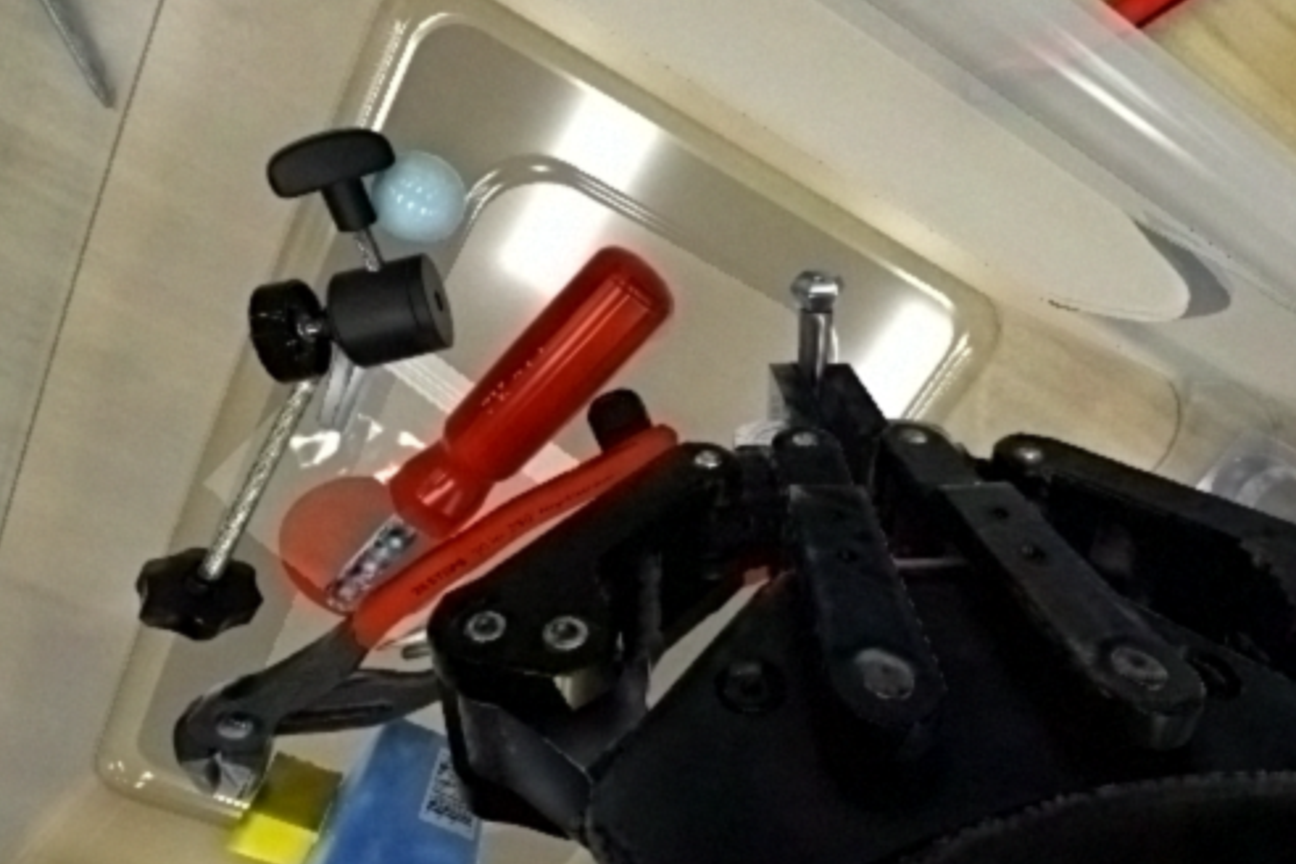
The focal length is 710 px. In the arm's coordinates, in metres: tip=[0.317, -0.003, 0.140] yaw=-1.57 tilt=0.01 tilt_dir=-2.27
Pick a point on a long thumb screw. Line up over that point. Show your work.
Long thumb screw: pixel (175, 583)
Spot straight below the gripper: (770, 325)
Error right in the image: about -0.194 m
Error up in the image: about -0.077 m
Image right, in the arm's axes = (cos(yaw), sin(yaw)) = (cos(-1.57), sin(-1.57)) = (0.001, -1.000)
Image up, in the arm's axes = (-sin(yaw), cos(yaw)) = (1.000, 0.001)
Move = error right * image right + error up * image up = -0.194 * (0.001, -1.000) + (-0.077) * (1.000, 0.001) = (-0.077, 0.194) m
Target = tip + move = (0.317, -0.003) + (-0.077, 0.194) = (0.240, 0.191) m
Length of the move = sqrt((-0.077)^2 + 0.194^2) = 0.209 m
Lined up to begin with (within 0.02 m)? 0.209 >= 0.02, so no
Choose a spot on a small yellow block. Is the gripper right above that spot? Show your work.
Small yellow block: pixel (296, 804)
Spot straight below the gripper: (770, 325)
Error right in the image: about -0.179 m
Error up in the image: about -0.185 m
Image right, in the arm's axes = (cos(yaw), sin(yaw)) = (cos(-1.57), sin(-1.57)) = (0.001, -1.000)
Image up, in the arm's axes = (-sin(yaw), cos(yaw)) = (1.000, 0.001)
Move = error right * image right + error up * image up = -0.179 * (0.001, -1.000) + (-0.185) * (1.000, 0.001) = (-0.185, 0.179) m
Target = tip + move = (0.317, -0.003) + (-0.185, 0.179) = (0.132, 0.176) m
Length of the move = sqrt((-0.185)^2 + 0.179^2) = 0.257 m
Lined up (within 0.02 m)? 0.257 >= 0.02, so no
